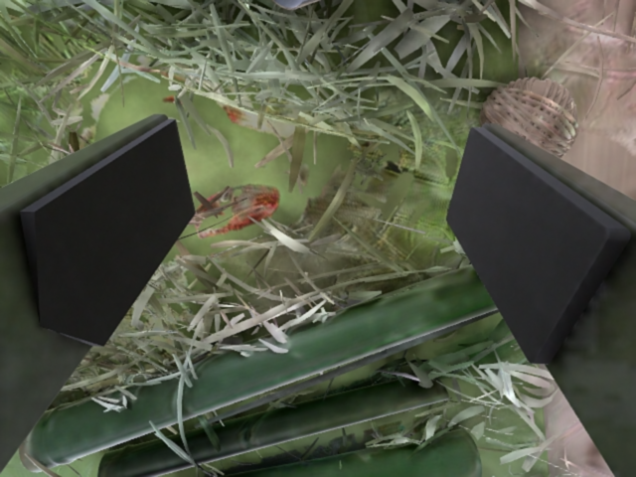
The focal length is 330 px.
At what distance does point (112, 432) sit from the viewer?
0.623 feet

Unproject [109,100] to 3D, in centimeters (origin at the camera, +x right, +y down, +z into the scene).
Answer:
(-9.9, -6.6, 15.8)

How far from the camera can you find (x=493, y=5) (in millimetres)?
167

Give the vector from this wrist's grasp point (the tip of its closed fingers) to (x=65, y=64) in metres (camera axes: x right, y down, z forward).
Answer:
(-0.112, -0.057, 0.050)

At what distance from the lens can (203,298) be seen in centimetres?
19.3

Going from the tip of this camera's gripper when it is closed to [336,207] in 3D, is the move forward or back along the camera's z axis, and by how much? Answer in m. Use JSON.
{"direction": "forward", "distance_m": 0.081}

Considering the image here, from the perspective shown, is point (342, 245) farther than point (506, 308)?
Yes

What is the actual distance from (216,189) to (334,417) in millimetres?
176

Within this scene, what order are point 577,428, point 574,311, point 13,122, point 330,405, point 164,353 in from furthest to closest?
1. point 577,428
2. point 330,405
3. point 164,353
4. point 13,122
5. point 574,311

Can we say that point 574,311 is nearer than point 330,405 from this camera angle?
Yes

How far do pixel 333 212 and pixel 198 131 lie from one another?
81 millimetres

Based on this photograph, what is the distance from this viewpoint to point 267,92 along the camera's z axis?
151 millimetres

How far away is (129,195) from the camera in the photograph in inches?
2.64

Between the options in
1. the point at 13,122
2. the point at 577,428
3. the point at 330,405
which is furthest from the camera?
the point at 577,428

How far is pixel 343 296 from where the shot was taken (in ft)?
0.731

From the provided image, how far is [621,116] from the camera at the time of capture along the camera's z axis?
0.215m

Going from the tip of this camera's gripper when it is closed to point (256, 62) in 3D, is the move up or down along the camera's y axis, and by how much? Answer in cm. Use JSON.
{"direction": "up", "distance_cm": 6.0}

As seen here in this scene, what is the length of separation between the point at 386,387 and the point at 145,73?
246mm

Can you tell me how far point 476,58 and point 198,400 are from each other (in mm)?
250

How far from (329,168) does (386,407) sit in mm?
175

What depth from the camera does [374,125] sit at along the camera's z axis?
0.164m

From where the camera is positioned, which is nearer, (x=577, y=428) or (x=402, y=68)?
(x=402, y=68)

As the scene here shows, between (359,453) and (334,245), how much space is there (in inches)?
7.13

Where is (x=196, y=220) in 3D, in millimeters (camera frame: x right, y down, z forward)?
(-66, -10, 179)

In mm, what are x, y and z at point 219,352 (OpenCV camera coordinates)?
(-61, 70, 205)

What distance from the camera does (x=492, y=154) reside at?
74 mm

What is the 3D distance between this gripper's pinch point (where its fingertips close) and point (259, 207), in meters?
0.102
